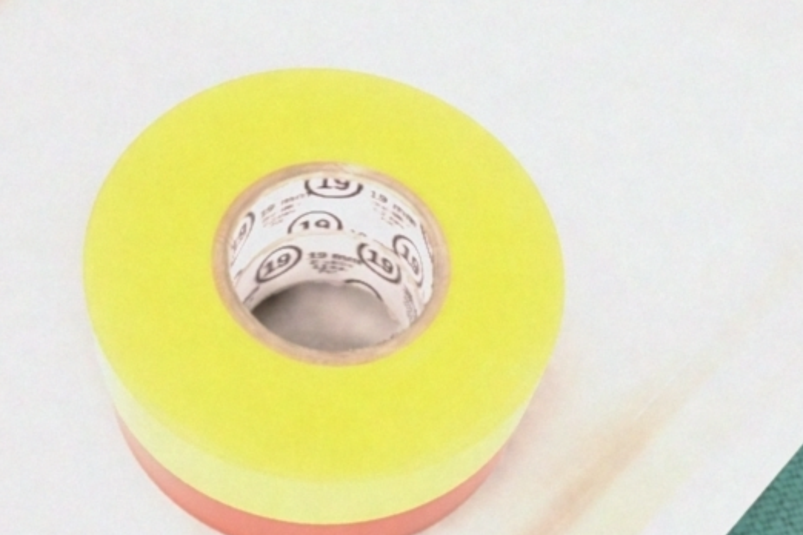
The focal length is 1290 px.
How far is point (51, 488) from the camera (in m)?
0.217
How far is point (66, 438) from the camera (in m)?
0.221
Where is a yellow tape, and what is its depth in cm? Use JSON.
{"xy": [256, 162], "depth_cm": 20.8}
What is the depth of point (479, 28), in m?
0.280
